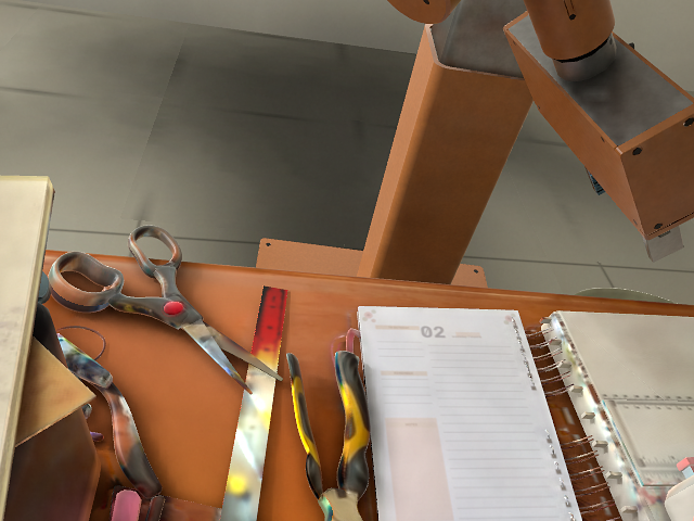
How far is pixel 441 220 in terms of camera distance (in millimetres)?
846

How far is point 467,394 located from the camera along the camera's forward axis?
1.558ft

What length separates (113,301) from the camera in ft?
1.562

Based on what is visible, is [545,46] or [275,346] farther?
[275,346]

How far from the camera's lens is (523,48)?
37.9 centimetres

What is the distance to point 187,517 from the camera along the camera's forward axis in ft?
1.222

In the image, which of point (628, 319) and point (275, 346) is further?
point (628, 319)

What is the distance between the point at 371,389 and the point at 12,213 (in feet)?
1.003

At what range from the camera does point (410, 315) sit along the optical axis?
0.529 m

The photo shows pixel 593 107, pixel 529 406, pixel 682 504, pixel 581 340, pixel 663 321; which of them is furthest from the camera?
pixel 663 321

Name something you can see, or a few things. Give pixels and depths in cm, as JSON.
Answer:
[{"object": "scissors", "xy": [167, 305], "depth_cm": 48.0}, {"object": "white ring bound planner", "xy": [437, 364], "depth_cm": 49.3}, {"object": "long ruler", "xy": [247, 481], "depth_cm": 39.7}]

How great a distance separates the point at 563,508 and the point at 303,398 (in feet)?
0.686

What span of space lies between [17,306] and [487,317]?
0.417 meters

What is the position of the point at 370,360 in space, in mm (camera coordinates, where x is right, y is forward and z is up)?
(20, 487, -88)

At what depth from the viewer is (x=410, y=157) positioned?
0.773 metres

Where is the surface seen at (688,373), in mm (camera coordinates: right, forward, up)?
(308, 513, -102)

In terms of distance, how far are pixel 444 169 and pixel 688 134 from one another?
0.491 m

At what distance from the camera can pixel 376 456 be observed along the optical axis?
1.399ft
